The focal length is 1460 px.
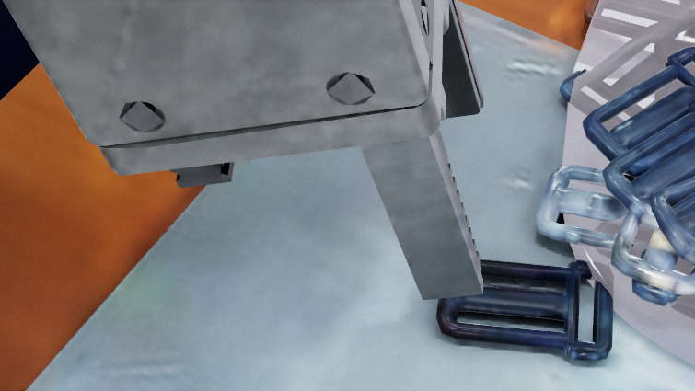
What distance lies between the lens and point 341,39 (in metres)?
0.161

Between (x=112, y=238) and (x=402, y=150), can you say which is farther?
(x=112, y=238)

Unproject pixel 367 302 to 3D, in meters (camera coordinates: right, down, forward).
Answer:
(0.005, 0.027, 0.373)

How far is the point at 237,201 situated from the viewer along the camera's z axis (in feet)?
1.294

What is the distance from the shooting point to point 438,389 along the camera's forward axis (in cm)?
35.6

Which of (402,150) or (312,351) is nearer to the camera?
(402,150)

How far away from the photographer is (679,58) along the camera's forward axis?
15.61 inches

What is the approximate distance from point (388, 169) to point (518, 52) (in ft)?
0.578

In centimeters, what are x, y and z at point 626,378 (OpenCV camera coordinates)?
(6.8, 4.5, 35.6)

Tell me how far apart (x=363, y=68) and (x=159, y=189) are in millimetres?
247

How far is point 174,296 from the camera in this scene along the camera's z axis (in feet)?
1.231

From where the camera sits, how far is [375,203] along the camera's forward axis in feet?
1.288

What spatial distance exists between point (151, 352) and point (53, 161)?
7.7 centimetres

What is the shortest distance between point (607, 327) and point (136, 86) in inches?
8.48

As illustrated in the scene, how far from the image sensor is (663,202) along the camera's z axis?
0.366m

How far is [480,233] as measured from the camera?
385 mm

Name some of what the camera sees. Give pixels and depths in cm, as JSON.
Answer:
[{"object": "dark plastic buckle", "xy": [507, 294], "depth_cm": 36.7}]

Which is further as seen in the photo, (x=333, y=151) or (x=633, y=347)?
(x=333, y=151)
